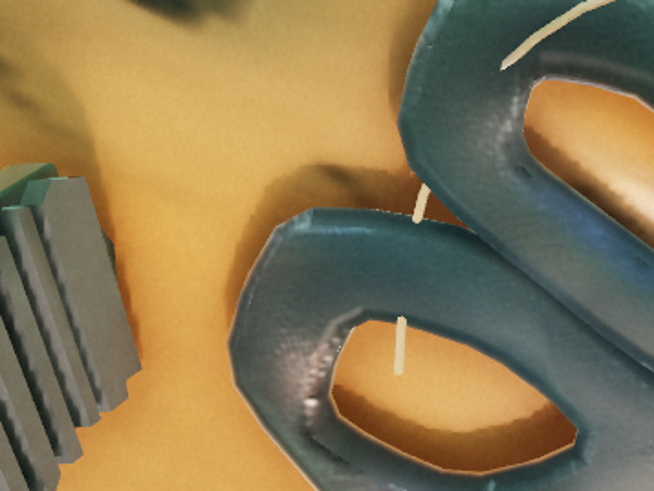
what is distance of the black handled scissors located at (512, 297) to the camera
Report lengths in millimeters. Digits only. -> 77
Does the gap between the lens and the spot at pixel (565, 303) exceed 140 mm? (yes/no) -> No.
Quick one: depth of the spot at pixel (598, 32) (millimeters)? Digits only. -> 72
Depth of the spot at pixel (491, 147) from the viewer (millimeters)? Digits only. -> 75
how far away is the spot at pixel (407, 262) from the camera in this shot
Report lengths in millimeters. Digits only. -> 79
Find the depth of the spot at pixel (396, 268). Report lengths in millimeters. Digits only. -> 80
